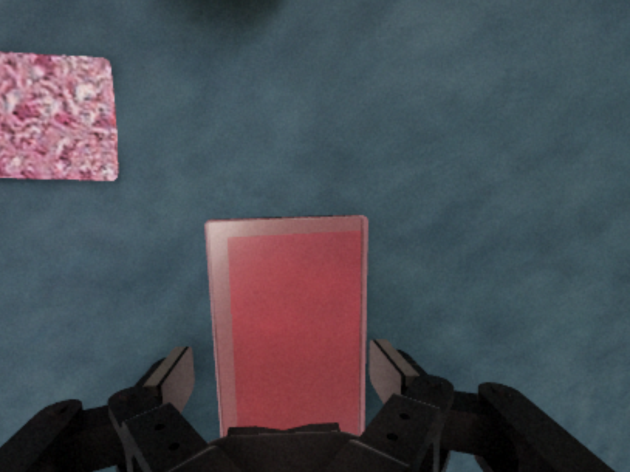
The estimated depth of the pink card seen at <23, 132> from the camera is 130 millimeters.
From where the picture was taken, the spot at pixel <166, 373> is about 102 millimeters away.
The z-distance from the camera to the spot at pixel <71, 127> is 135 millimeters.
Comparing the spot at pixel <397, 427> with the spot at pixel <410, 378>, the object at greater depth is the spot at pixel <410, 378>.
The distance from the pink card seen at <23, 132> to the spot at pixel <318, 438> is 180 millimeters.
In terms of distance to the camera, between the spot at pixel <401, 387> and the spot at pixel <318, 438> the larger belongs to the spot at pixel <401, 387>.
